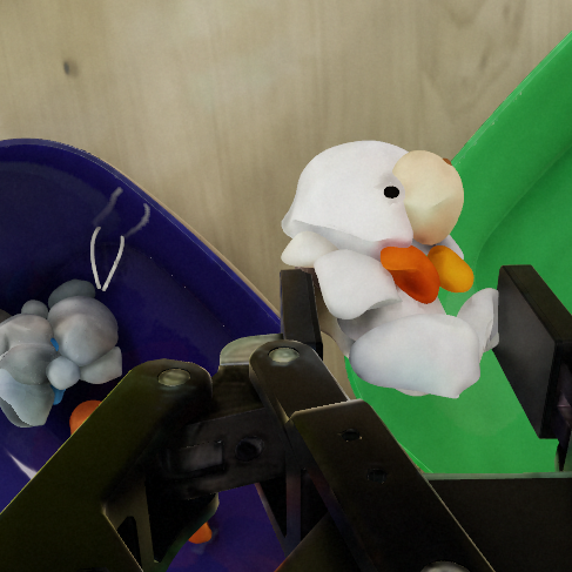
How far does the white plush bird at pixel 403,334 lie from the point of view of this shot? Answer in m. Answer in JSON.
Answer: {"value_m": 0.145}
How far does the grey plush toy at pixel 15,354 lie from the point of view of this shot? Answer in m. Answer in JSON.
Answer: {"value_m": 0.304}
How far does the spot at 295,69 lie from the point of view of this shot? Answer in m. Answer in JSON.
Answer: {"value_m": 0.309}
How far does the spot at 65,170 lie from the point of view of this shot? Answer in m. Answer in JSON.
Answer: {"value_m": 0.280}
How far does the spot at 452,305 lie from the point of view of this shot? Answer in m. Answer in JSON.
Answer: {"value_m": 0.318}
